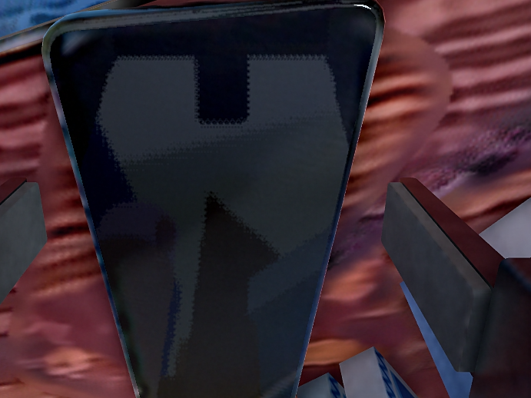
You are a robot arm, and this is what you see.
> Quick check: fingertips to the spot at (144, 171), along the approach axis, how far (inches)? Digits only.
0.4
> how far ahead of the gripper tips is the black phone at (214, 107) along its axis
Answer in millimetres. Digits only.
7
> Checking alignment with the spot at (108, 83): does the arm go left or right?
left
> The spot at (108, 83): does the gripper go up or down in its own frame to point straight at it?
up
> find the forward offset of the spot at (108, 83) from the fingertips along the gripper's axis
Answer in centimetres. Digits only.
0.5
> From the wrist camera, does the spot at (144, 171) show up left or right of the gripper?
left
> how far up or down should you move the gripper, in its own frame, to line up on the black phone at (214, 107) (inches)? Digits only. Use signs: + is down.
-1.0
